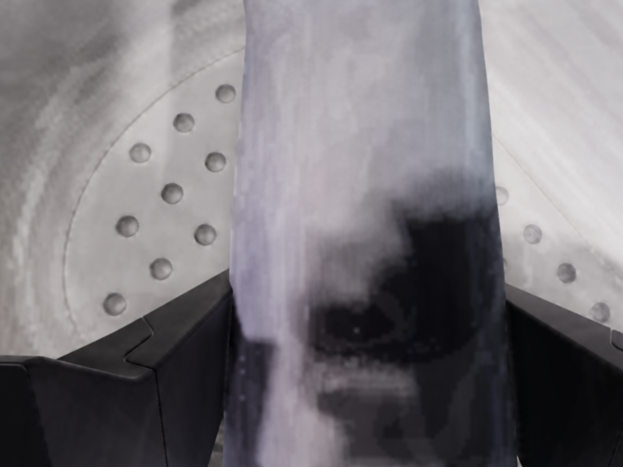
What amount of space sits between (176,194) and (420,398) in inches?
3.71

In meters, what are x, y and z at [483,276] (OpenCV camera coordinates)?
(0.031, 0.008, 0.084)

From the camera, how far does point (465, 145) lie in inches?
3.42

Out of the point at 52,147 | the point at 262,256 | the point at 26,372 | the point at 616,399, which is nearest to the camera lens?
the point at 26,372

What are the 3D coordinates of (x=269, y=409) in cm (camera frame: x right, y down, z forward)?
(-0.7, 3.1, 8.1)

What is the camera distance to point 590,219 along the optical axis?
15.4 cm

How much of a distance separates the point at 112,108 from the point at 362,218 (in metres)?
0.098

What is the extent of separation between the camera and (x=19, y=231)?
130 mm

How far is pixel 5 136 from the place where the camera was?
0.408 feet

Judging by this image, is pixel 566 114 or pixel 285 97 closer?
pixel 285 97

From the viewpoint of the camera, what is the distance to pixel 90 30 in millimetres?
130

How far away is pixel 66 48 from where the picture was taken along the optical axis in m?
0.128

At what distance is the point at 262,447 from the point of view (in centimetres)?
8.1

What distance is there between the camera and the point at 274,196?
8.7cm

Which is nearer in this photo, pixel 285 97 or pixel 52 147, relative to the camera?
pixel 285 97

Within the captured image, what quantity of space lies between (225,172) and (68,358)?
87mm

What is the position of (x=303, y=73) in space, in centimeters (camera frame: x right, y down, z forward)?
(-0.1, -3.1, 8.8)

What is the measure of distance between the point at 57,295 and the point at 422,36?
11.7 cm

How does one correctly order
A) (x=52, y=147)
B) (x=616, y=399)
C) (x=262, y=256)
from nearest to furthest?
(x=616, y=399) < (x=262, y=256) < (x=52, y=147)

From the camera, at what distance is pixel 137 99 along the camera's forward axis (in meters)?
0.142

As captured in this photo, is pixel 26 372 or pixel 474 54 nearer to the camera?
pixel 26 372

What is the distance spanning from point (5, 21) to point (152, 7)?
4.1 centimetres

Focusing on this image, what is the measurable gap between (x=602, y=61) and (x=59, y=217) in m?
0.166
